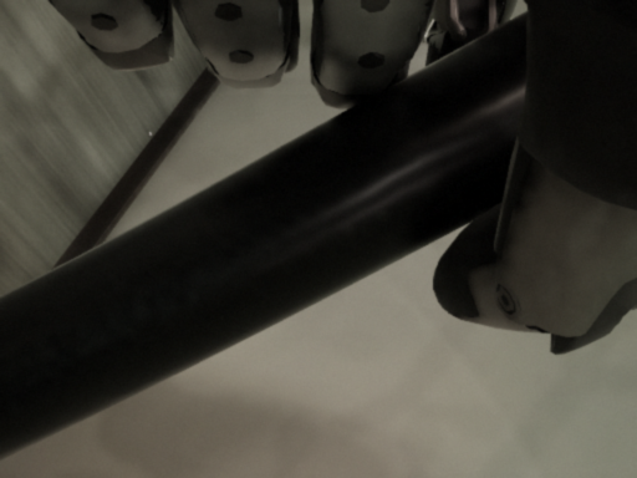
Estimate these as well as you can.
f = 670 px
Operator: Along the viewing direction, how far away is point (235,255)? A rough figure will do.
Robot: 8 centimeters
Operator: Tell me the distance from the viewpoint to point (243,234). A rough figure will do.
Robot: 8 centimeters
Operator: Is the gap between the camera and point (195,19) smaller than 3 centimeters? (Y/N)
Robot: N
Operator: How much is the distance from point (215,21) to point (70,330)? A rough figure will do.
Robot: 4 centimeters
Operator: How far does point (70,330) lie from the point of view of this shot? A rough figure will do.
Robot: 9 centimeters
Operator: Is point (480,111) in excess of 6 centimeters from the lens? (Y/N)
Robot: Y
